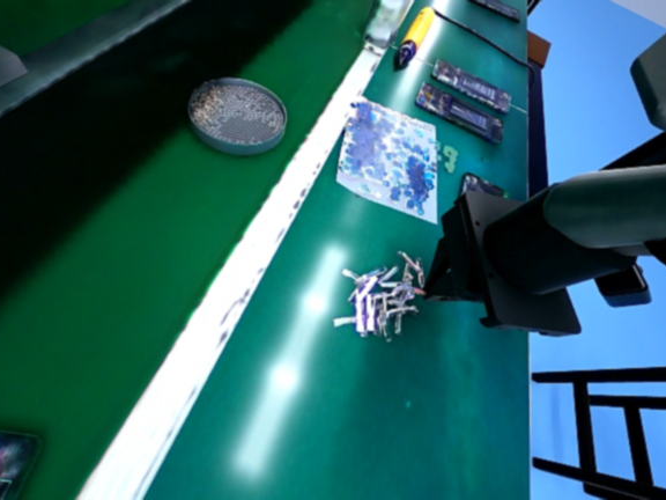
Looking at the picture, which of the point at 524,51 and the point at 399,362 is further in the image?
the point at 524,51

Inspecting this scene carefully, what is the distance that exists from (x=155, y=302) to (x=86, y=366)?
0.209 feet

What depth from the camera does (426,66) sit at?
0.556 metres

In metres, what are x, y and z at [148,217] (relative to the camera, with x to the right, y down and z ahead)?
(-0.185, -0.033, 0.251)

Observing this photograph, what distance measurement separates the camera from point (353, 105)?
418 millimetres

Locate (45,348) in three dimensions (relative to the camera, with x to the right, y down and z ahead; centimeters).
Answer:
(-21.9, 7.5, 18.2)

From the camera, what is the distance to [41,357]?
0.180 m

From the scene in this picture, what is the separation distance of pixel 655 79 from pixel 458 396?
0.486 meters

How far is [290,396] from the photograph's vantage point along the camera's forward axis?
0.752 ft

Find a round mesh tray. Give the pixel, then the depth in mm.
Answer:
[228, 101], 339 mm

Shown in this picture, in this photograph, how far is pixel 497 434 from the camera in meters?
0.274

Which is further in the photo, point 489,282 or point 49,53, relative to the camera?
point 49,53

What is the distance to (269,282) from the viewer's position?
26.6cm

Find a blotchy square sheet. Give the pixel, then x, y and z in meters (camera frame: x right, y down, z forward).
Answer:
[399, 159], at (0.090, -0.130, 0.403)

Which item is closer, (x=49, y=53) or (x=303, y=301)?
(x=303, y=301)

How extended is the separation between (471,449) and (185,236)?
1.082 feet

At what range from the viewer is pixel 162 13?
38.6 centimetres

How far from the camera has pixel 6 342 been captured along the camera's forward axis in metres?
0.176

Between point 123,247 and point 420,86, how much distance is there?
0.538 meters
